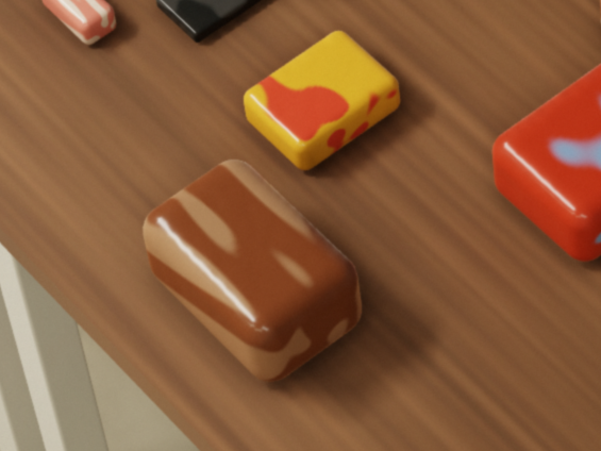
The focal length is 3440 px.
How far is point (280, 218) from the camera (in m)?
2.286
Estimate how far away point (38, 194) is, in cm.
240.9
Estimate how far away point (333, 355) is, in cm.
229.8
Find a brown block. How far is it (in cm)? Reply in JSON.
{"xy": [241, 250], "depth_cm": 227.4}
